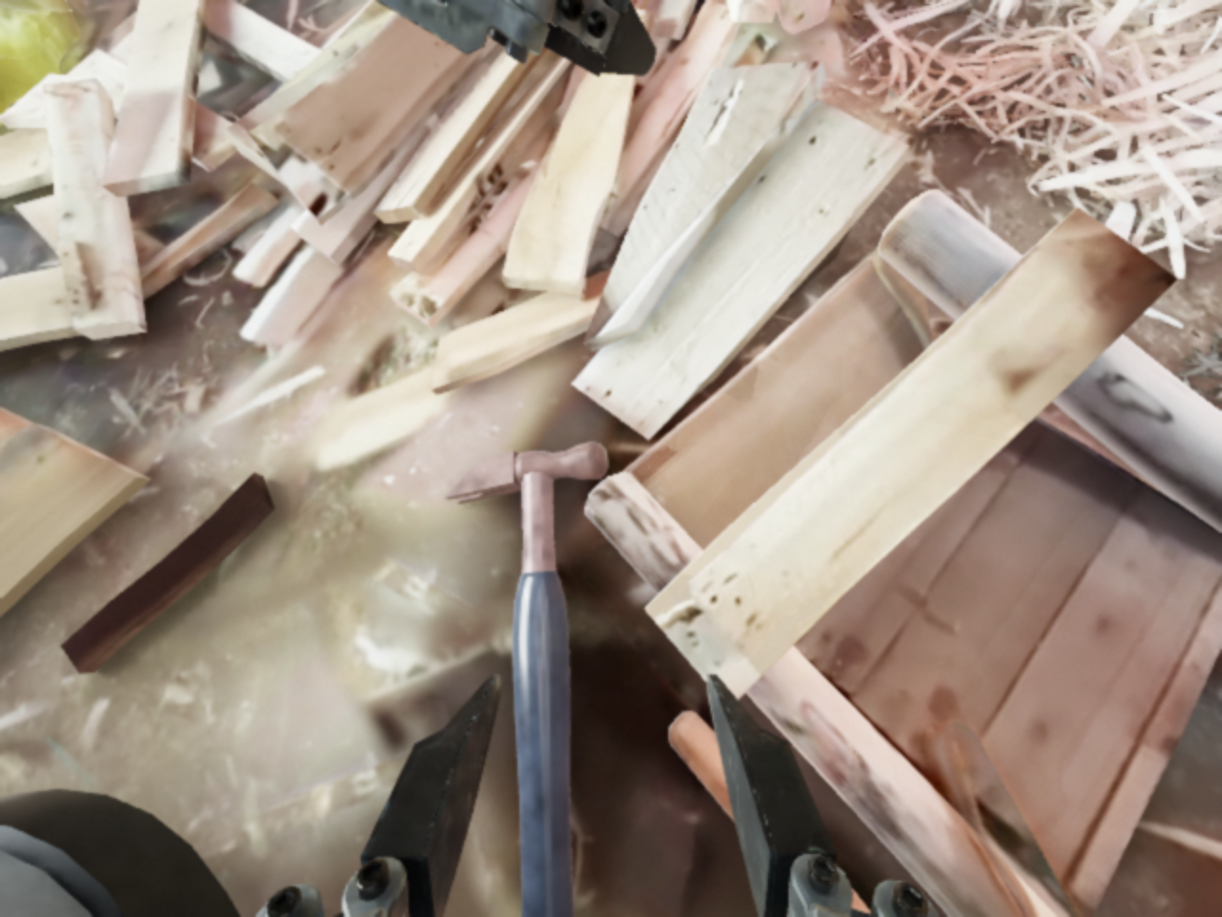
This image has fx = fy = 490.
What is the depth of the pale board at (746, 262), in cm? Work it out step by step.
Physical span ~ 24.4 cm
Opposite edges: (615, 416), (866, 124)
Apparent span = sqrt((866 - 615)**2 + (416 - 124)**2) = 385 px
Depth = focal length * physical span / apparent span = 490 * 24.4 / 385 = 31.1 cm
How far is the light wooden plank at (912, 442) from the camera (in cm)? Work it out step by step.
Physical span ~ 30.6 cm
Opposite edges: (685, 658), (1125, 240)
Apparent span = sqrt((1125 - 685)**2 + (658 - 240)**2) = 607 px
Depth = focal length * physical span / apparent span = 490 * 30.6 / 607 = 24.7 cm
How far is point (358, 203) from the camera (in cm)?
42.4
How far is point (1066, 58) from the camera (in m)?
0.41
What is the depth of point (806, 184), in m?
0.32
